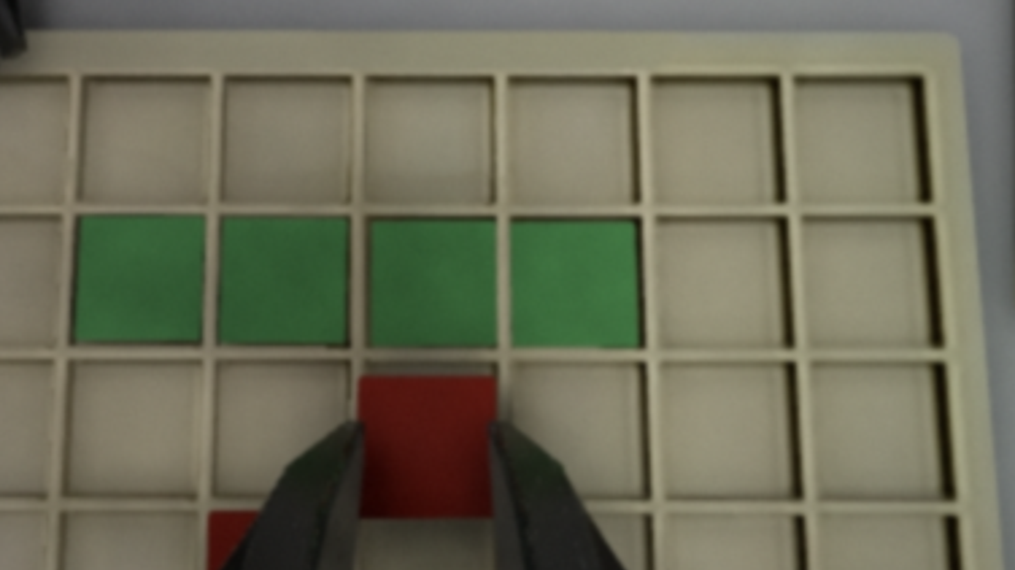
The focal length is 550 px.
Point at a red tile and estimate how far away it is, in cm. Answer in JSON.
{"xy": [446, 455], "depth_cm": 9.7}
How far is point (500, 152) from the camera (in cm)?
11.1
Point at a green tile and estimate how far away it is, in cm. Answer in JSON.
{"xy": [422, 293], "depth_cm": 10.8}
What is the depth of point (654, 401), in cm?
10.7
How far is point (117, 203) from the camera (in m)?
0.111
